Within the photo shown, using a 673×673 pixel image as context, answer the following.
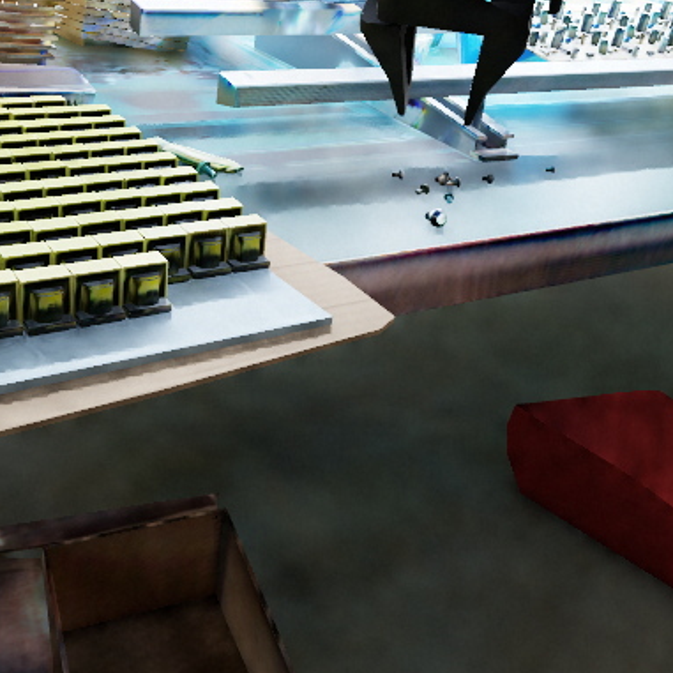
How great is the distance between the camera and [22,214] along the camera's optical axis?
0.40 metres

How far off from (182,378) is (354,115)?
417 mm

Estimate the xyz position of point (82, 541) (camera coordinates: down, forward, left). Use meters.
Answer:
(0.224, 1.009, 0.278)

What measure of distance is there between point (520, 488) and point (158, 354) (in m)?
1.23

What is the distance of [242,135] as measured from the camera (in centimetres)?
63.2

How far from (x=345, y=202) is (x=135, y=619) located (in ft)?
2.41

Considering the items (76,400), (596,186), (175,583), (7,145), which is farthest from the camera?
(175,583)

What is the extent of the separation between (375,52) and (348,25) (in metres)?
0.27

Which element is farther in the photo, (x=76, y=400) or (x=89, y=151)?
(x=89, y=151)

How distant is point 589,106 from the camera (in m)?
0.82

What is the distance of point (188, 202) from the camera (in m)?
0.43

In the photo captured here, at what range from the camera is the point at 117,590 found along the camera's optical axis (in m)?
1.07

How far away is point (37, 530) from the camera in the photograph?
1043mm

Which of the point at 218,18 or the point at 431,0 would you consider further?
the point at 218,18

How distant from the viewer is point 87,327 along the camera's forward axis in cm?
35.9

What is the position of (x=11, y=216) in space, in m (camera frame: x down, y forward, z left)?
(-0.053, 0.402, 0.144)

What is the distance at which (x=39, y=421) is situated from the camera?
30.9 centimetres
